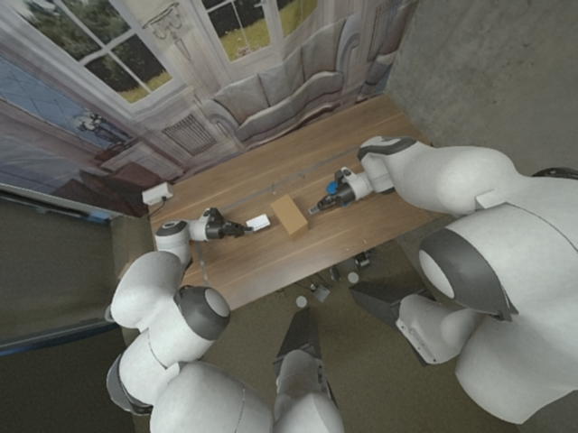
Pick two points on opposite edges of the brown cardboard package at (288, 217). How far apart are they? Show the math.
Actual size ≈ 9.2 cm
Opposite edges: (280, 223), (299, 210)
Size in the image = √((299 - 280)² + (223 - 210)²) = 23 px
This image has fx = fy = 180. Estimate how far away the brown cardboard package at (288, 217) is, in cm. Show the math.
Distance = focal length · actual size / size in the image = 180 · 9.2 / 23 = 72.0 cm
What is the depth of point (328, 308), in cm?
149.9
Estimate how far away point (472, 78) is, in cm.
65.1
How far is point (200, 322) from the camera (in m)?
0.306
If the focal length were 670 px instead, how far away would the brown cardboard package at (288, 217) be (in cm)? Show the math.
Distance = focal length · actual size / size in the image = 670 · 9.2 / 23 = 268.0 cm
